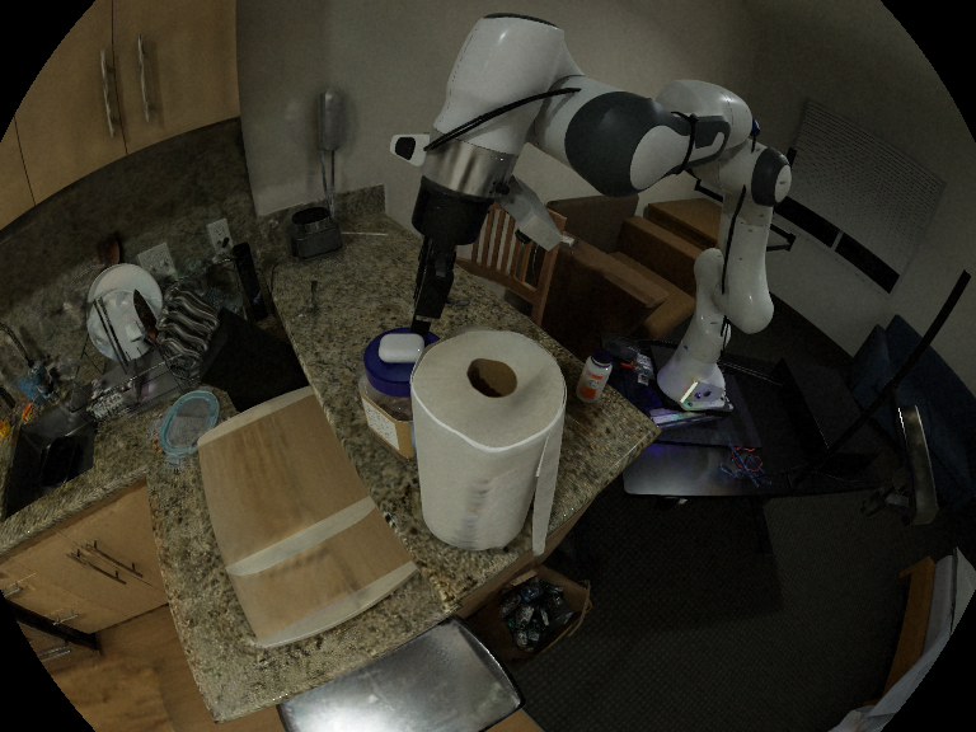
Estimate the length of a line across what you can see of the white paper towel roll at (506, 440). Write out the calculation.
Actual size: about 13.2 cm
Opposite edges: (414, 430), (560, 447)
Size in pixels = sqrt((560 - 414)^2 + (447 - 430)^2) = 147 px
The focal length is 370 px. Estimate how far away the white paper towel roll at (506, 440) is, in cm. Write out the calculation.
Distance from the camera = focal length * actual size / size in pixels = 370 * 13.2 / 147 = 33.2 cm
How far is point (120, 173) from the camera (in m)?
0.564
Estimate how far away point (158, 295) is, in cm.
76.1
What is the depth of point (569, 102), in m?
0.258
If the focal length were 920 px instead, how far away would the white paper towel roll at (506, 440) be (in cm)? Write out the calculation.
Distance from the camera = focal length * actual size / size in pixels = 920 * 13.2 / 147 = 82.6 cm
